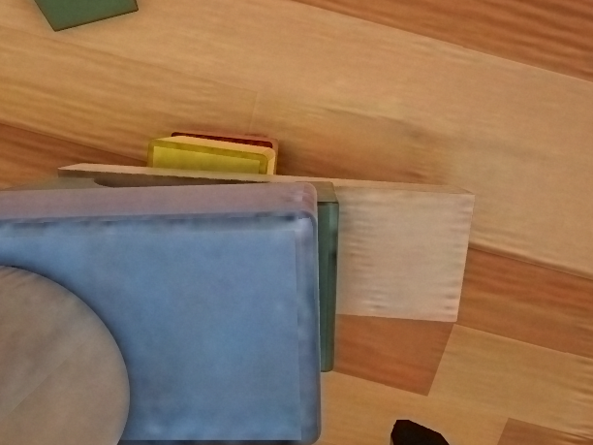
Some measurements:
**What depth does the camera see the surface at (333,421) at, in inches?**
8.1 in

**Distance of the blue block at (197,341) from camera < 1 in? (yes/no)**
No

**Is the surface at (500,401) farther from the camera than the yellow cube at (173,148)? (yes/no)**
Yes

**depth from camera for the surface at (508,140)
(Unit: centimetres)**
18.4 cm

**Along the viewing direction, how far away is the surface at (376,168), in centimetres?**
18.7 cm

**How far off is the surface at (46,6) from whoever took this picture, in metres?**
0.174 m

